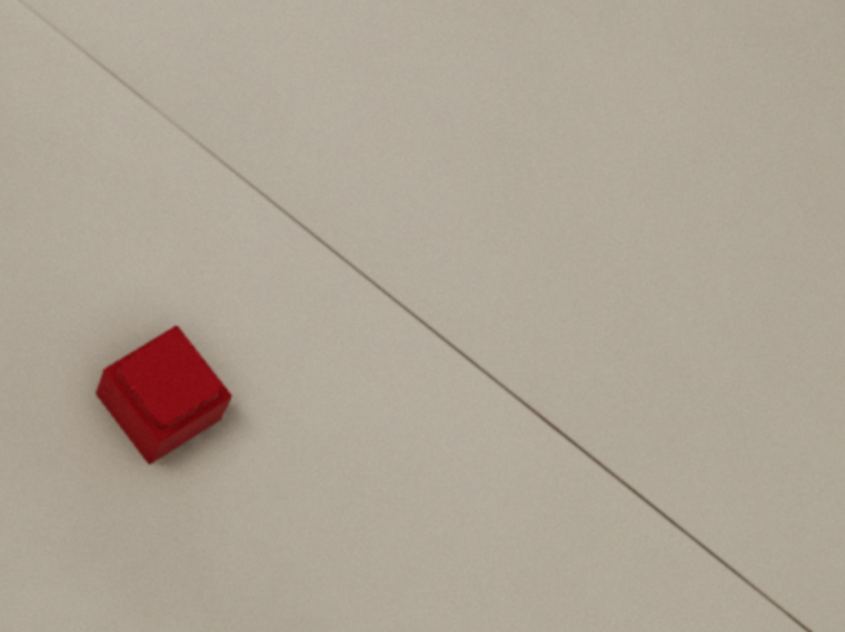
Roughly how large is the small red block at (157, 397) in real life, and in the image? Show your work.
Physical size ≈ 3.7 cm
Endpoints: (120, 426), (205, 361)
Apparent size = sqrt((205 - 120)^2 + (426 - 361)^2) = 107 px
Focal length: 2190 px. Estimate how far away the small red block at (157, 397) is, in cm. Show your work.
Depth = focal length * physical size / apparent size = 2190 * 3.7 / 107 = 75.7 cm
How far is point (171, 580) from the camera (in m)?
0.718
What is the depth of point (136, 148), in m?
0.796
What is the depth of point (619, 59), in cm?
85.2
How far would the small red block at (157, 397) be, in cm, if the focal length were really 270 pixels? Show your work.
Depth = focal length * physical size / apparent size = 270 * 3.7 / 107 = 9.3 cm
